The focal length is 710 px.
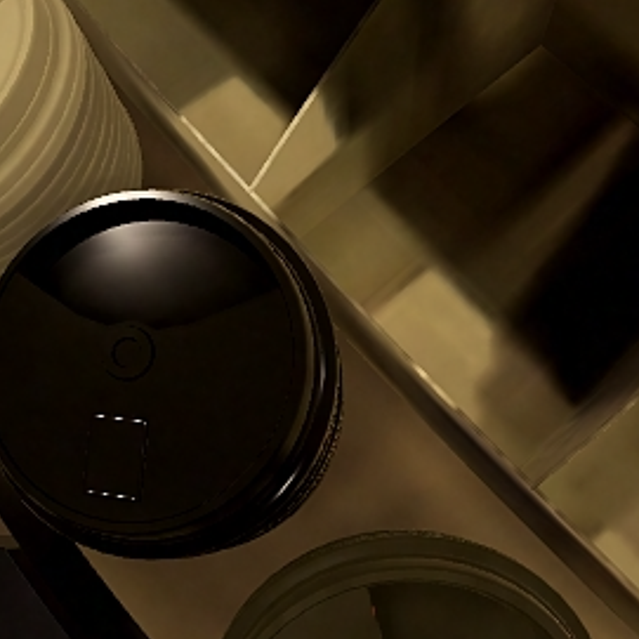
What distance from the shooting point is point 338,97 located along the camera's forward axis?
172mm

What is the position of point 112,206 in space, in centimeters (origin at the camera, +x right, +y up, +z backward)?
(-5.1, 2.7, -16.8)

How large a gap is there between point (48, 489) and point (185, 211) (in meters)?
0.073

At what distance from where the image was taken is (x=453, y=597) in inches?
5.83

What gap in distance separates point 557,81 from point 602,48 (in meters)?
0.025

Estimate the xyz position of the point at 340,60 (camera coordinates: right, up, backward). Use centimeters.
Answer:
(0.5, 6.0, -15.8)

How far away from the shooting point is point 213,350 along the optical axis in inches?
6.15

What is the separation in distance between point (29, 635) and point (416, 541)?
73.7cm

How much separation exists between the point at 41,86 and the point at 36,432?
86 mm

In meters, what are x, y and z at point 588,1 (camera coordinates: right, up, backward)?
(0.089, 0.104, -0.206)

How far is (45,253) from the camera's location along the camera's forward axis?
6.69 inches

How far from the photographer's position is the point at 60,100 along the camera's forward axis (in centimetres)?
17.0

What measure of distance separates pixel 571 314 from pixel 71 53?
0.555ft

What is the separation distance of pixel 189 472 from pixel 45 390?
0.129ft

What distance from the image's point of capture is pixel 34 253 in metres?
0.166

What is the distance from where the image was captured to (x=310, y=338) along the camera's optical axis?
0.159 m

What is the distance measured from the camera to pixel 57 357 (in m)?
0.158

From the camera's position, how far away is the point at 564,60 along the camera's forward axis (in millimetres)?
240
